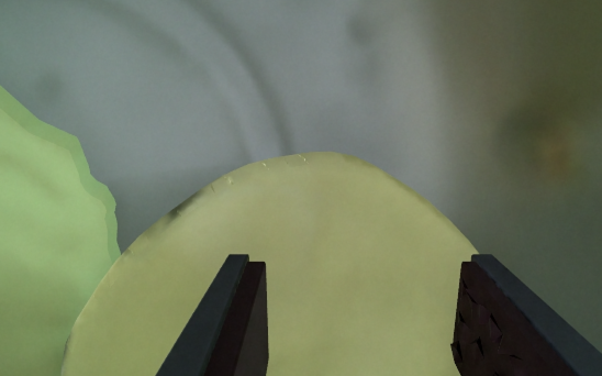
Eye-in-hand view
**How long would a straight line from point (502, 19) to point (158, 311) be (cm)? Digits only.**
10.3

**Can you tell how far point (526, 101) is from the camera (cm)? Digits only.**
8.8

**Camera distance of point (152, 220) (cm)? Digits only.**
11.2

